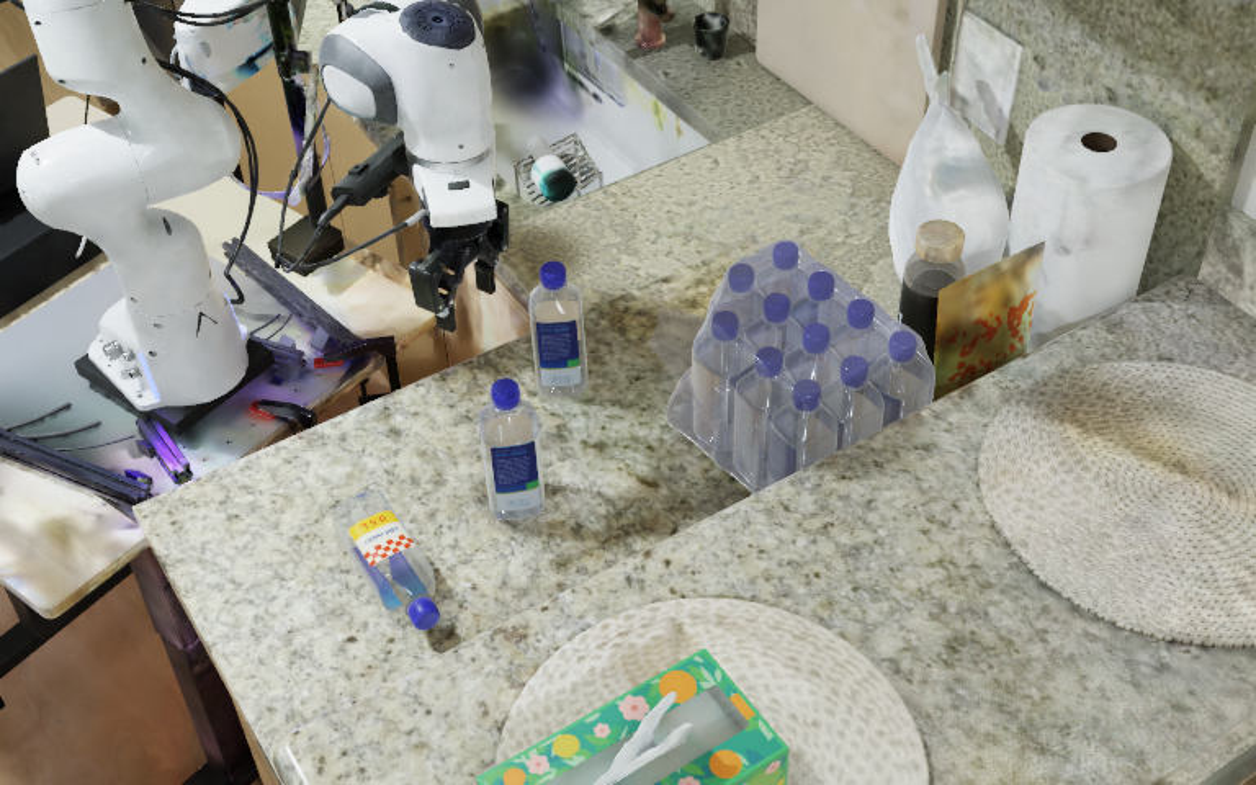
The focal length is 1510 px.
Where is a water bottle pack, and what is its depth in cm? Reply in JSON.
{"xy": [789, 394], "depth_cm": 158.2}
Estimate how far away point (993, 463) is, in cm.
157.6
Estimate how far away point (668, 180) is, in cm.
215.8
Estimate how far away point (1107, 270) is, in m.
1.737
